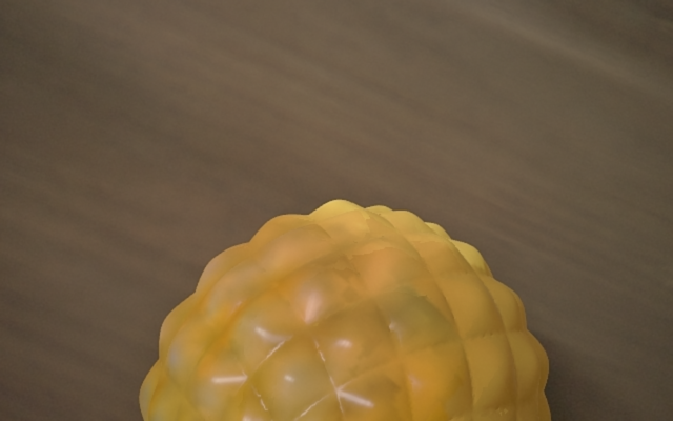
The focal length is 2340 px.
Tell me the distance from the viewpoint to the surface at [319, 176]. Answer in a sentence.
It's roughly 60.3 centimetres from the lens.

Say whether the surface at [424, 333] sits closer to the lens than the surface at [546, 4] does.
Yes.

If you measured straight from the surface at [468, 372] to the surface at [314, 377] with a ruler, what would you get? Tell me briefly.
Straight line: 3.4 centimetres.

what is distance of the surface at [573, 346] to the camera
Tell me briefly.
Looks like 58.9 centimetres.

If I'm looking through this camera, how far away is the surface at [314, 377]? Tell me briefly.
Maybe 49.3 centimetres.

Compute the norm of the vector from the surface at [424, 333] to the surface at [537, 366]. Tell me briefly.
Approximately 3.4 centimetres.

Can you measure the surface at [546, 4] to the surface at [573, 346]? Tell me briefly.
Estimated: 10.0 centimetres.

